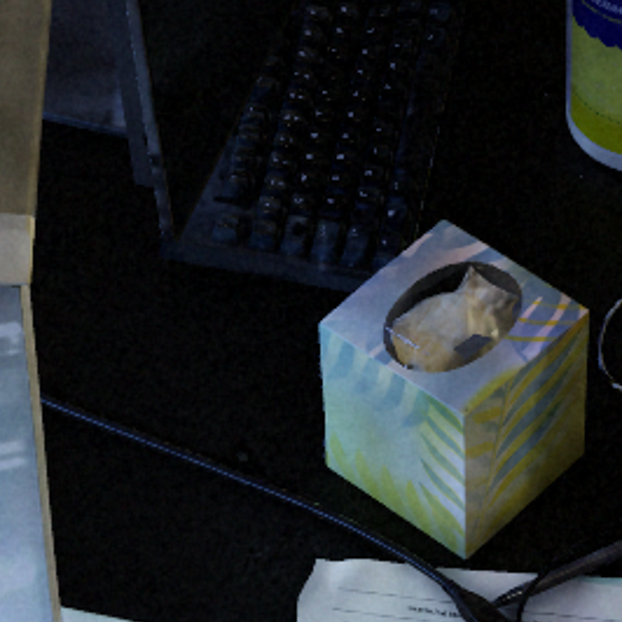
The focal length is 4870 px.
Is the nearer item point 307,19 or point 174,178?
point 174,178

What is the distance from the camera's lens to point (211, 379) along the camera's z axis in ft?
9.737

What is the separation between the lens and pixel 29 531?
8.500 ft

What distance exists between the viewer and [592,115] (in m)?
3.047

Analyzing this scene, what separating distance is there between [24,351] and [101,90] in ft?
2.059

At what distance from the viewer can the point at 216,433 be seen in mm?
2939

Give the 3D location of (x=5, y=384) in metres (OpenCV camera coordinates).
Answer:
(-0.159, 0.038, 2.534)

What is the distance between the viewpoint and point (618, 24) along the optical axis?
2973 mm

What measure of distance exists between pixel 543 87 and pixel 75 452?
1.370ft

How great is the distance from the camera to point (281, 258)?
117.90 inches

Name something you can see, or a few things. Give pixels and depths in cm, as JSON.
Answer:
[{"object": "black cable", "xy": [473, 606], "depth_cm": 282.1}, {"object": "black computer monitor", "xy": [148, 57], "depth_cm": 280.7}]

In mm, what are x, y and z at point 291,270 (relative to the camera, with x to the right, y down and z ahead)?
(-12, -25, 2998)

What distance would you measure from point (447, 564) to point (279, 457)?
0.131 metres

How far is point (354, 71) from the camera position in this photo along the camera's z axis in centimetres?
309.2

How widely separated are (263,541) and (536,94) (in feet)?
1.326

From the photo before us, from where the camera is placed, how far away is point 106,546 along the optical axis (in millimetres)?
2883
